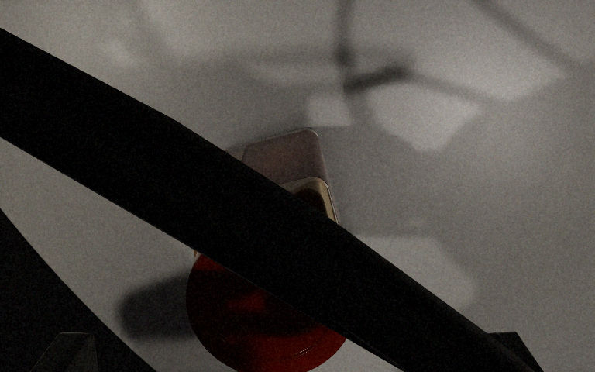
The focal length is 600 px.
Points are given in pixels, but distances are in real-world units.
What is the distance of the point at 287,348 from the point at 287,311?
0.035 ft

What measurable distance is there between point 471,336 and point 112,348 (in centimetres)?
115.3

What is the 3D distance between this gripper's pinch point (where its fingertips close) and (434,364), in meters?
0.11

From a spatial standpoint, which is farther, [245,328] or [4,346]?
[4,346]

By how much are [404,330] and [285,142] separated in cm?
19.4

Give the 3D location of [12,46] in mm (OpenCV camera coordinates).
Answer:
(-14, -7, 29)

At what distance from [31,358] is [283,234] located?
1.22 metres

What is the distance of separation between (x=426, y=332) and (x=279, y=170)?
0.16 meters

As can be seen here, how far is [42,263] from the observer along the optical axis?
104.8 centimetres

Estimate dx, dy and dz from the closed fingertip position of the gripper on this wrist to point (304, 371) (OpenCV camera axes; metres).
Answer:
(0.004, 0.012, 0.013)

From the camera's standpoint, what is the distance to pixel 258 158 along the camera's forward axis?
0.705ft

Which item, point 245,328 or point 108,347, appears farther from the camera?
point 108,347

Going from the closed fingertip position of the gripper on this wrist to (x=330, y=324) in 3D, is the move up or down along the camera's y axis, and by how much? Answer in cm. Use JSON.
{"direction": "up", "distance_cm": 2.9}

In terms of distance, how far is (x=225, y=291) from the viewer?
0.496ft

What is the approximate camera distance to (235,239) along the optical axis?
34mm

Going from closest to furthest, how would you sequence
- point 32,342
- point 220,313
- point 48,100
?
point 48,100
point 220,313
point 32,342

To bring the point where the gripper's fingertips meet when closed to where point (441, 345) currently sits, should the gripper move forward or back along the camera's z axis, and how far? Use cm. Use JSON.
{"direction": "back", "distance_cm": 10.9}

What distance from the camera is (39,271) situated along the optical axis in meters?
1.05

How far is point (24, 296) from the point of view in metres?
1.06

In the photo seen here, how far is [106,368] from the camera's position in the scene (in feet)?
3.63

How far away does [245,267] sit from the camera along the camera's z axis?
3.5 cm

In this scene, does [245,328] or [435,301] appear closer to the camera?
[435,301]

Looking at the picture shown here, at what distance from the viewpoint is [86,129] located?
0.03 meters

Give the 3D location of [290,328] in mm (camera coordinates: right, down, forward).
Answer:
(-2, 37, 154)

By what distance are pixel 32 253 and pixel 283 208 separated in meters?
1.11

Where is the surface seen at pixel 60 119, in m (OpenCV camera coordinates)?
(-0.012, -0.003, 0.030)

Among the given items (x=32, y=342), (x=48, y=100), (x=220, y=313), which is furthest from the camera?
(x=32, y=342)
